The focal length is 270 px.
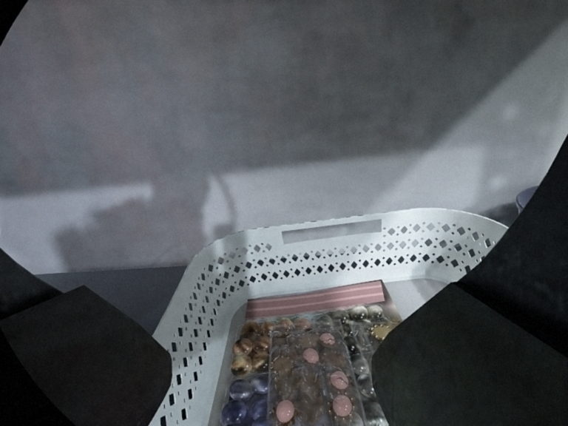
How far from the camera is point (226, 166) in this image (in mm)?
307

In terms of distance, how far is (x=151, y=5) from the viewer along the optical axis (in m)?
0.247

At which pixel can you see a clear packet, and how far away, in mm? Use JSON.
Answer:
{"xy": [296, 381], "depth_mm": 167}

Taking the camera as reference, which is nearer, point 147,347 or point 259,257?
point 147,347

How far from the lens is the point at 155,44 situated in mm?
260

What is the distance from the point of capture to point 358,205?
31.4cm

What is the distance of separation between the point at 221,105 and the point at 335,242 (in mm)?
185

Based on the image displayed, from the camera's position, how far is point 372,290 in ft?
0.854

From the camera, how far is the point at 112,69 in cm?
27.2

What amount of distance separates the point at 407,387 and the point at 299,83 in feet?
0.864

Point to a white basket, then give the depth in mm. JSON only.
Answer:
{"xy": [214, 370], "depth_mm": 206}

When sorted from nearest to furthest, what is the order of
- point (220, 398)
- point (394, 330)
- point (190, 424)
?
point (394, 330) → point (190, 424) → point (220, 398)

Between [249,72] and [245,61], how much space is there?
10 millimetres

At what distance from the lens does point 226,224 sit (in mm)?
339

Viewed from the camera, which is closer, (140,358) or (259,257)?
(140,358)

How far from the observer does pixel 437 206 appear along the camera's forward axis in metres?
0.308

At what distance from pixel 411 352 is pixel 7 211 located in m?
0.497

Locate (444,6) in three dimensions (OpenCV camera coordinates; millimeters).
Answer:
(139, -179, 231)

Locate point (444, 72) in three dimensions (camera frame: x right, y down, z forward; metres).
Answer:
(0.151, -0.133, 0.252)
